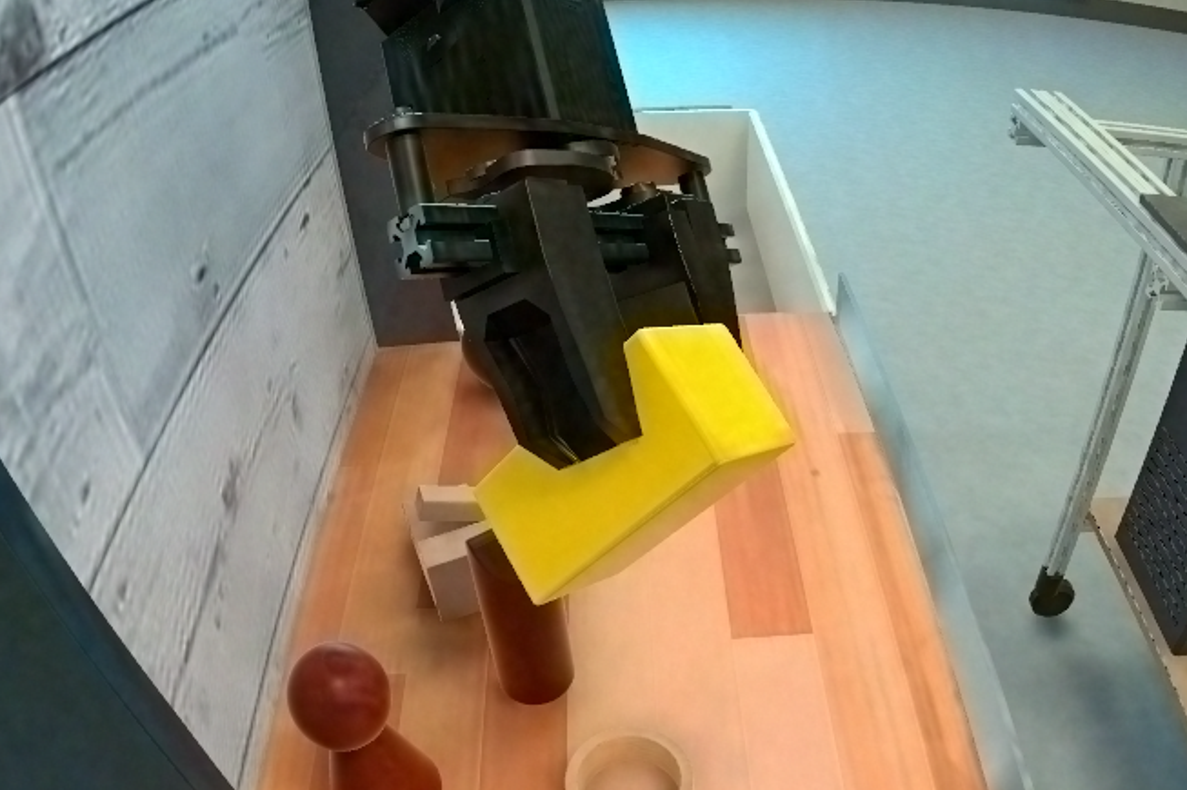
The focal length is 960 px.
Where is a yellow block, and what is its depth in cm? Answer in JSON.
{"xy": [706, 427], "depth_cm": 16.9}
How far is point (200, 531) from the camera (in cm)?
27.4
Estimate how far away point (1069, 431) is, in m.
1.302
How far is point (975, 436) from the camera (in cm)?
129.1
